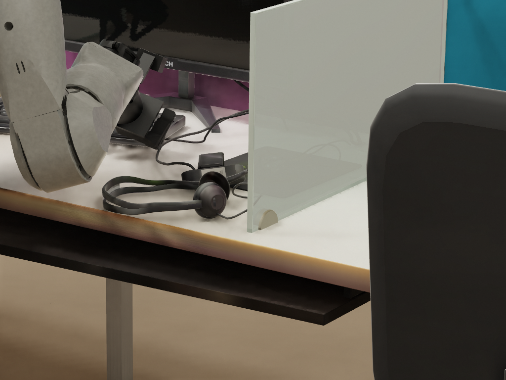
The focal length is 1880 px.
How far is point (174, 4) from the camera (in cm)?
307.3
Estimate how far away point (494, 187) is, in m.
2.00
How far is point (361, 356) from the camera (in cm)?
415.0
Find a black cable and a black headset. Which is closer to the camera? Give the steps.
Black cable: at (198, 132), depth ≈ 299.6 cm
Black headset: at (212, 188), depth ≈ 257.1 cm
Compare the depths: 257.1 < 299.6
Closer to the camera: black headset
